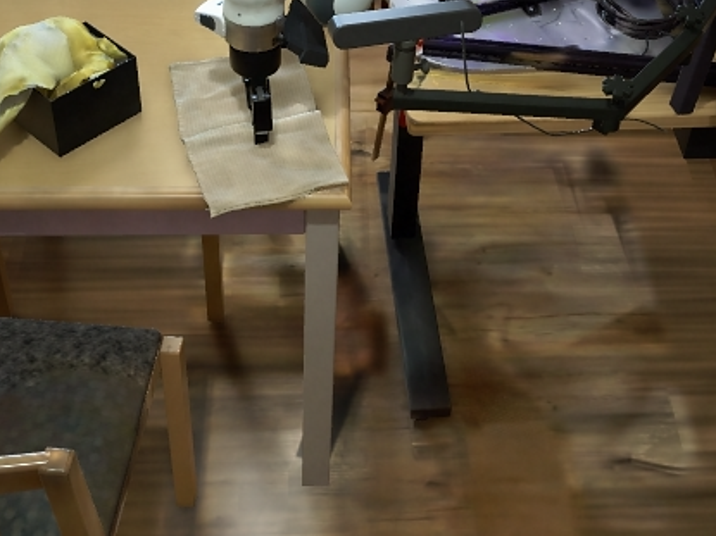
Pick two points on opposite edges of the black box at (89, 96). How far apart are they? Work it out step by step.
True size: about 18.4 cm
Opposite edges: (50, 149), (125, 48)
Apparent size = sqrt((125 - 50)^2 + (149 - 48)^2) = 126 px
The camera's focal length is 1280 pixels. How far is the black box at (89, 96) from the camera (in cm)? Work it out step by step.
Distance = focal length * true size / apparent size = 1280 * 18.4 / 126 = 186.9 cm
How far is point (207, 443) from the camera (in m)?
2.424
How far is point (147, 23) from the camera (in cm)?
213.0
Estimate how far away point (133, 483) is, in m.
2.346
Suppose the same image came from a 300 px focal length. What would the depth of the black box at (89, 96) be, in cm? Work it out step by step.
Distance = focal length * true size / apparent size = 300 * 18.4 / 126 = 43.8 cm
